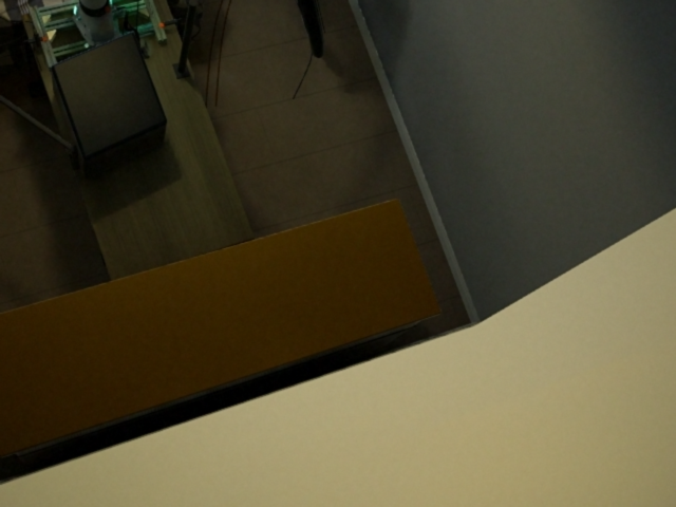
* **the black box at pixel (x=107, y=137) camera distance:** 4.17m
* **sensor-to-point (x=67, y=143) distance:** 4.24m
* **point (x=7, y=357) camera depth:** 3.99m
